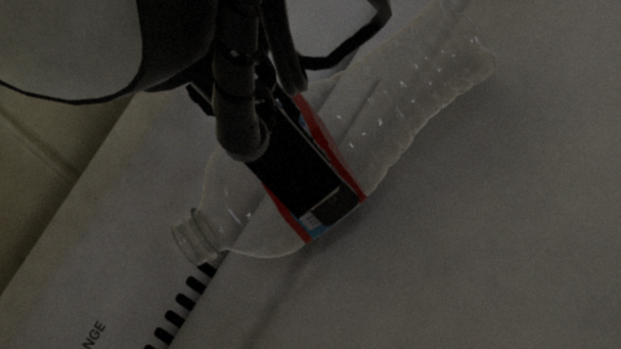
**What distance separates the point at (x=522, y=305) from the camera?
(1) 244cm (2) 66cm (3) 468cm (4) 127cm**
2

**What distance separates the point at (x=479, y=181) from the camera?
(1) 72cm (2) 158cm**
1

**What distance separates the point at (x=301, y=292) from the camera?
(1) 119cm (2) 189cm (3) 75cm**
3

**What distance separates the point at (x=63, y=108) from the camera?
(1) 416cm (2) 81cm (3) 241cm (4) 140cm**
2

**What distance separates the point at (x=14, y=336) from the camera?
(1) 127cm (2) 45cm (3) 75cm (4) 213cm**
3

